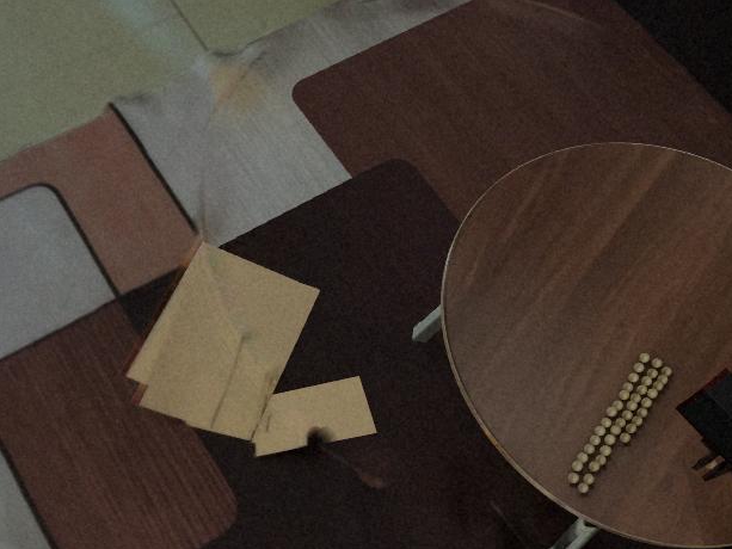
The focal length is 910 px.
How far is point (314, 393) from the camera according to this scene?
1548 mm

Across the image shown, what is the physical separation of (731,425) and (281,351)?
0.75 metres

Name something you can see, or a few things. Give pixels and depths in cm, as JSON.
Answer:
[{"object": "beige paper sheets", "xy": [244, 326], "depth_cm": 158.4}]

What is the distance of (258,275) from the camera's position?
163.3cm

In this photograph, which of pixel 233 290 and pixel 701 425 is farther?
pixel 233 290

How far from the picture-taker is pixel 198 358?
1546mm

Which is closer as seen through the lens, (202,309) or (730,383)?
(730,383)

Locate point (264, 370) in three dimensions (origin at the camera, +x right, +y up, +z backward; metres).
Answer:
(-0.176, -0.165, -1.550)

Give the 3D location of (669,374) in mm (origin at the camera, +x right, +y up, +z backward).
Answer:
(415, -138, -1301)

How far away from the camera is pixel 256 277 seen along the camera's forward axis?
1630 mm

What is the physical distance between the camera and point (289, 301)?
5.306 feet

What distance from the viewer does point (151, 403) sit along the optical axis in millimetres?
1499

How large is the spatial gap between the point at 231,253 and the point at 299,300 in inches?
6.09

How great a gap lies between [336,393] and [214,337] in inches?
9.15

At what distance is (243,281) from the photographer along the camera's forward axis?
162.3 centimetres

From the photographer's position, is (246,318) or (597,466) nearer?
(597,466)

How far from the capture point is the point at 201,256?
1.64 metres

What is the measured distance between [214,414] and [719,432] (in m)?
0.78
